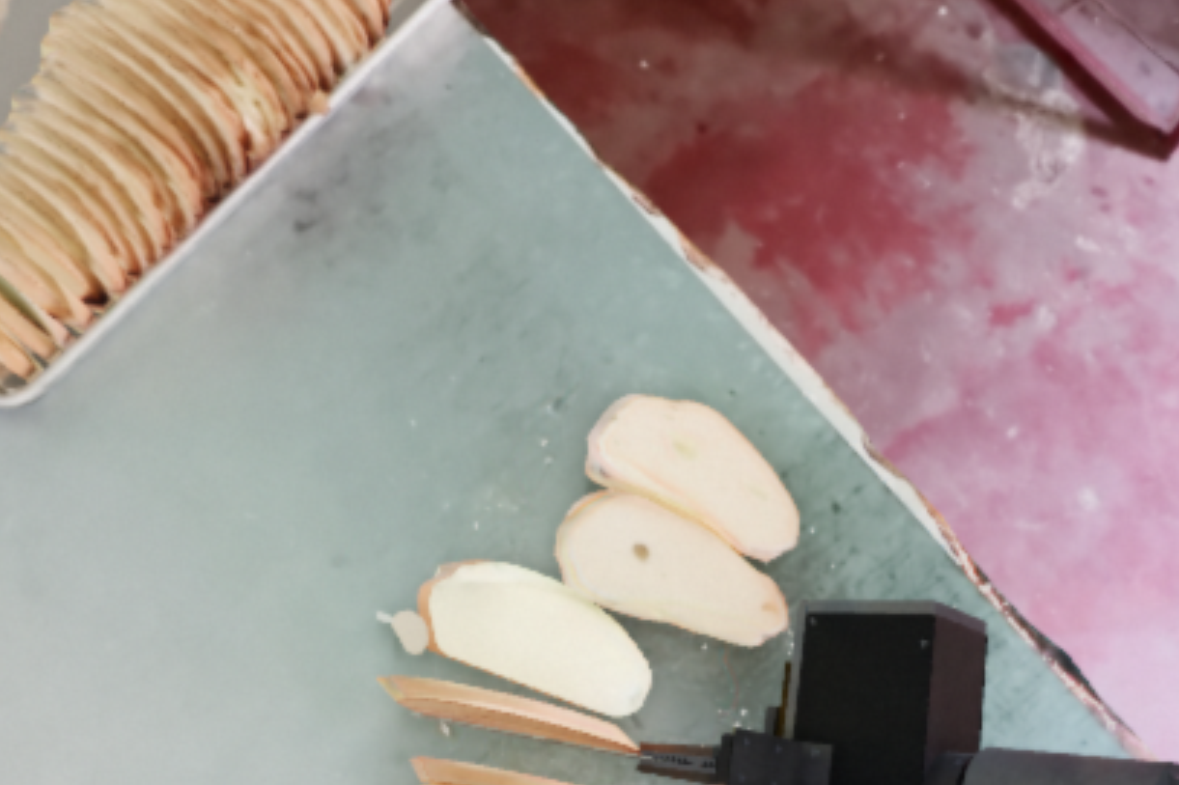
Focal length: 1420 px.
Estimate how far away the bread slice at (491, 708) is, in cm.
75.1
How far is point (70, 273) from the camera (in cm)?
87.5
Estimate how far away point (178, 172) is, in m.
0.893
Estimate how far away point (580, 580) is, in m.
0.797
